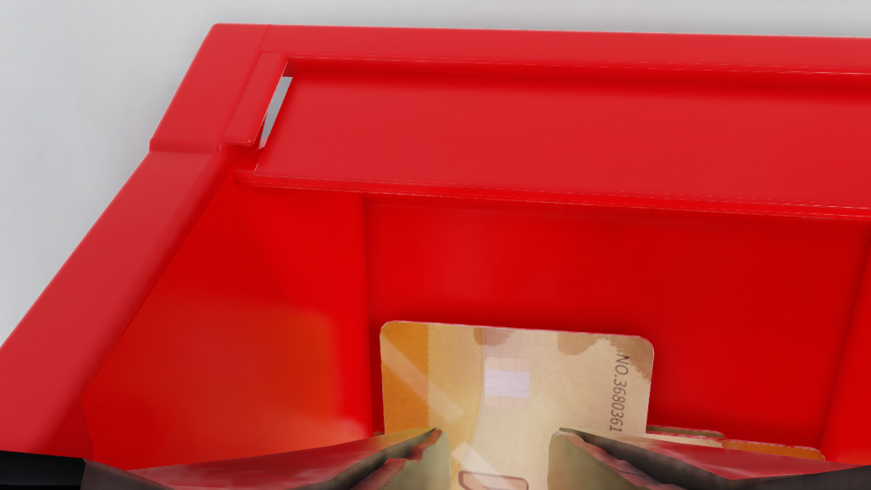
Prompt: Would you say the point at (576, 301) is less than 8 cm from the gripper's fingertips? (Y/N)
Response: Y

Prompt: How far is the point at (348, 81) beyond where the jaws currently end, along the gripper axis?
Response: 1.7 cm

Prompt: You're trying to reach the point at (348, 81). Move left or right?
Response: left

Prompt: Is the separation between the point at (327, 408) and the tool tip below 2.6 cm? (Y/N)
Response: N

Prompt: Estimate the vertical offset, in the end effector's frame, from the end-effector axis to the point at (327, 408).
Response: down: 1.4 cm

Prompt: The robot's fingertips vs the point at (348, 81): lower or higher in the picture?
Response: lower

